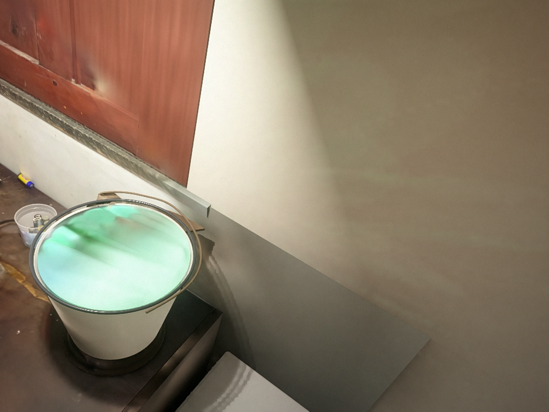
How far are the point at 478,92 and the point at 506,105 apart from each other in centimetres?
3.4

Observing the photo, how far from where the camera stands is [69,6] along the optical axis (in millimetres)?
711

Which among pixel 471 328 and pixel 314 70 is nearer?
pixel 314 70

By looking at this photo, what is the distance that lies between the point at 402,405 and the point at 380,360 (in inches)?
4.61

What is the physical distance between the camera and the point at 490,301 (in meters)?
0.579

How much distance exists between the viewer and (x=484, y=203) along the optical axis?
521 mm

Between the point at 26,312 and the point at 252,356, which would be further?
the point at 252,356

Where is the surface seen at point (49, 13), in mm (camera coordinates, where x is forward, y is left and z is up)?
(742, 417, 357)

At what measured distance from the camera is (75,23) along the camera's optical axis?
737 millimetres

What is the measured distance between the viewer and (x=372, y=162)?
0.570 metres

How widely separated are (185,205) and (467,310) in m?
0.533

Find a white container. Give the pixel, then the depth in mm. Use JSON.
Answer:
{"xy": [118, 340], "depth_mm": 657}

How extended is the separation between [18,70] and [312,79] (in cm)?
68.7

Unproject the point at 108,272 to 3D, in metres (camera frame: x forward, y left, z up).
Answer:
(0.622, 0.259, -0.103)

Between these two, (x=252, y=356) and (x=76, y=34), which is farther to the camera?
(x=252, y=356)

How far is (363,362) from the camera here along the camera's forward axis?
0.757 metres

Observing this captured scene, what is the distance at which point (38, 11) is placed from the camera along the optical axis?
75.5cm

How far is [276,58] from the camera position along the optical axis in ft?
1.866
